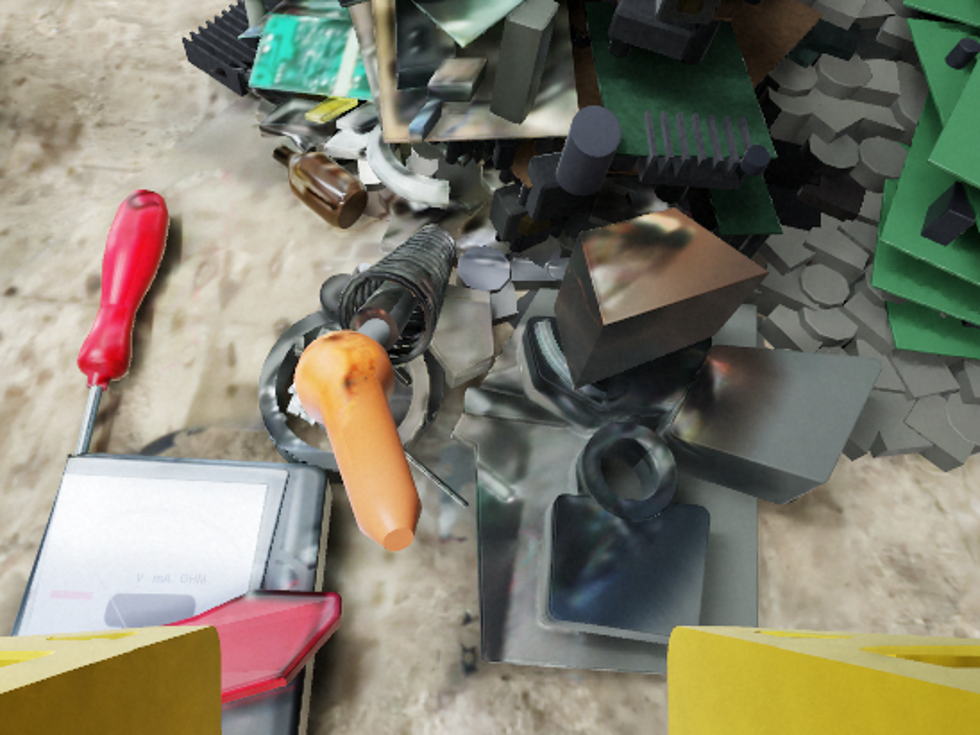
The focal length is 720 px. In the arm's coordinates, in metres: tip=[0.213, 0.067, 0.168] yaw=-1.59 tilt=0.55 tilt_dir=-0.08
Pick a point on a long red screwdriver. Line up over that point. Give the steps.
Long red screwdriver: at (122, 283)
Where the gripper would land: (398, 705)
Error right in the image ≈ -0.140 m
Error up in the image ≈ 0.180 m
Image right, in the arm's axes = (cos(yaw), sin(yaw)) = (cos(-1.59), sin(-1.59)) = (-0.019, -1.000)
Image up, in the arm's axes = (-sin(yaw), cos(yaw)) = (1.000, -0.019)
Move = error right × image right + error up × image up = -0.140 × (-0.019, -1.000) + 0.180 × (1.000, -0.019) = (0.183, 0.137) m
Target = tip + move = (0.213, 0.067) + (0.183, 0.137) = (0.396, 0.204) m
Distance to move = √(0.183² + 0.137²) = 0.229 m
Lined up to begin with (within 0.02 m)? 0.229 ≥ 0.02, so no
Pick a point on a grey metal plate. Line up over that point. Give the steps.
Grey metal plate: at (535, 464)
Where the gripper would land: (398, 705)
Error right in the image ≈ 0.062 m
Error up in the image ≈ 0.096 m
Image right, in the arm's axes = (cos(yaw), sin(yaw)) = (cos(-1.59), sin(-1.59)) = (-0.019, -1.000)
Image up, in the arm's axes = (-sin(yaw), cos(yaw)) = (1.000, -0.019)
Move = error right × image right + error up × image up = 0.062 × (-0.019, -1.000) + 0.096 × (1.000, -0.019) = (0.095, -0.064) m
Target = tip + move = (0.213, 0.067) + (0.095, -0.064) = (0.308, 0.003) m
Distance to move = √(0.095² + (-0.064)²) = 0.115 m
Lined up to begin with (within 0.02 m)? 0.115 ≥ 0.02, so no
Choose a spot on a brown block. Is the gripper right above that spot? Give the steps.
Brown block: at (673, 294)
Where the gripper would land: (398, 705)
Error right in the image ≈ 0.100 m
Error up in the image ≈ 0.134 m
Image right, in the arm's axes = (cos(yaw), sin(yaw)) = (cos(-1.59), sin(-1.59)) = (-0.019, -1.000)
Image up, in the arm's axes = (-sin(yaw), cos(yaw)) = (1.000, -0.019)
Move = error right × image right + error up × image up = 0.100 × (-0.019, -1.000) + 0.134 × (1.000, -0.019) = (0.132, -0.103) m
Target = tip + move = (0.213, 0.067) + (0.132, -0.103) = (0.345, -0.036) m
Distance to move = √(0.132² + (-0.103)²) = 0.167 m
Lined up (within 0.02 m)? 0.167 ≥ 0.02, so no
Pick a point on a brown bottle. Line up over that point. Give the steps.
Brown bottle: at (306, 176)
Where the gripper would land: (398, 705)
Error right in the image ≈ -0.055 m
Error up in the image ≈ 0.250 m
Image right, in the arm's axes = (cos(yaw), sin(yaw)) = (cos(-1.59), sin(-1.59)) = (-0.019, -1.000)
Image up, in the arm's axes = (-sin(yaw), cos(yaw)) = (1.000, -0.019)
Move = error right × image right + error up × image up = -0.055 × (-0.019, -1.000) + 0.250 × (1.000, -0.019) = (0.251, 0.050) m
Target = tip + move = (0.213, 0.067) + (0.251, 0.050) = (0.464, 0.117) m
Distance to move = √(0.251² + 0.050²) = 0.256 m
Lined up to begin with (within 0.02 m)? 0.256 ≥ 0.02, so no
